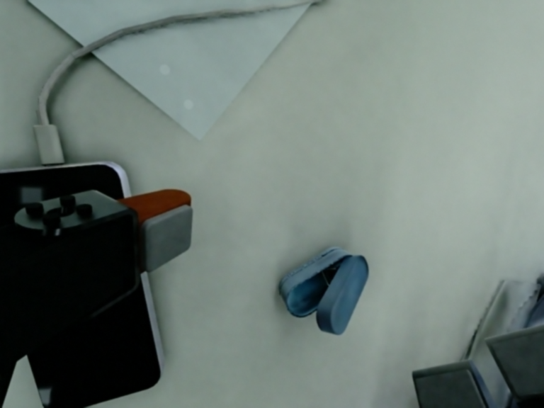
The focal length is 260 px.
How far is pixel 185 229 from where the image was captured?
0.111m

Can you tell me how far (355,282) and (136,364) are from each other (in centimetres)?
15.6

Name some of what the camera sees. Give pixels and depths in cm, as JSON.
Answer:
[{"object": "charging lead plug", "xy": [49, 148], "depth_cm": 14.3}, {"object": "blue hinged gadget", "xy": [312, 292], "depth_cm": 20.6}, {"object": "white paper sheet", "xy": [202, 88], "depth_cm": 16.9}, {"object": "thin cord", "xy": [290, 4], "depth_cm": 17.2}]

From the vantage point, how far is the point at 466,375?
120 mm

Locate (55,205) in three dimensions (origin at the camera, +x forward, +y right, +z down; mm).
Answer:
(79, -66, 1)

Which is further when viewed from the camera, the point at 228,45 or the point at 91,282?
the point at 228,45

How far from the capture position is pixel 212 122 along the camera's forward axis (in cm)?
17.5

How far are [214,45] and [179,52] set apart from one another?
23mm

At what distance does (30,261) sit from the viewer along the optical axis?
0.063 m

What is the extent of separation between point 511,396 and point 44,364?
480 mm

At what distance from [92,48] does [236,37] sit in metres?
0.084

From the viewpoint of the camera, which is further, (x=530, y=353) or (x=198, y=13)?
(x=198, y=13)

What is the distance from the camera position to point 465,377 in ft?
0.392

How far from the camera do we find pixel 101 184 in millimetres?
149

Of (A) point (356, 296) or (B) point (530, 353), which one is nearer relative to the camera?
(B) point (530, 353)

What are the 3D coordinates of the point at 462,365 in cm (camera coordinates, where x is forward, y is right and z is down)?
(12.6, 9.3, 7.9)

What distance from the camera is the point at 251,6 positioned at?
16.9 centimetres

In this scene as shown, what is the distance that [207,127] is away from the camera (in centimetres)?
17.4
